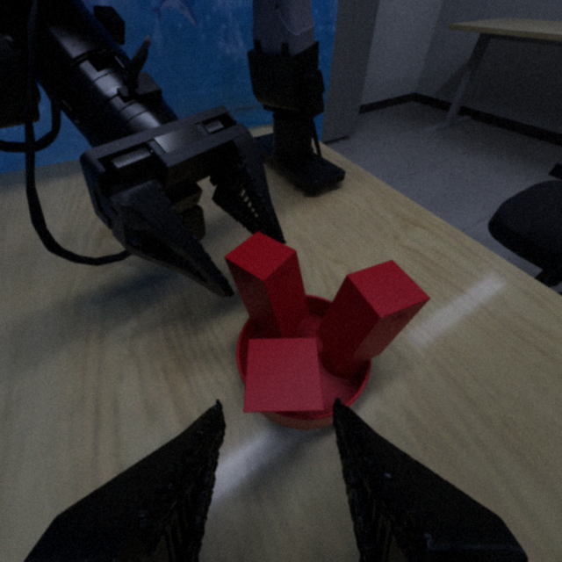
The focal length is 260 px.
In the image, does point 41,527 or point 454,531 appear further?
point 41,527

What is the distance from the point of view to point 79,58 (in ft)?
0.492

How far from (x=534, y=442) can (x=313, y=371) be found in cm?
18.4

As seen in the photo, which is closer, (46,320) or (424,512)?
(424,512)

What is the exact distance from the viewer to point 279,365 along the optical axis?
0.126m

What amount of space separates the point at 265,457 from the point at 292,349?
0.324ft

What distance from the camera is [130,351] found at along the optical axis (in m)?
0.231

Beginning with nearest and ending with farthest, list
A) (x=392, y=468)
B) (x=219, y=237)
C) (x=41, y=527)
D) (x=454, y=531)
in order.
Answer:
(x=454, y=531), (x=392, y=468), (x=41, y=527), (x=219, y=237)

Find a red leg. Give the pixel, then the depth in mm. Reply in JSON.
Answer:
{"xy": [291, 389], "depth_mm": 119}

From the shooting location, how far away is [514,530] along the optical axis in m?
0.154

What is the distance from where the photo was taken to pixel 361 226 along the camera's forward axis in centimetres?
34.5

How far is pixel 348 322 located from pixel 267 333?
0.073 m

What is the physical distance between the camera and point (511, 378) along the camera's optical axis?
8.33 inches

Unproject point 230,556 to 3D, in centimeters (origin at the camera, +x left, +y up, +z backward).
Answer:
(2.8, -15.5, -14.8)

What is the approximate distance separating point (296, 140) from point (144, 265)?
0.280 meters

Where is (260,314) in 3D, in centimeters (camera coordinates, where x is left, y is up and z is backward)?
(1.6, -2.5, -19.8)

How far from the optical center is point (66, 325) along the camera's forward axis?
0.249 metres

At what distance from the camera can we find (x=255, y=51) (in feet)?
1.048
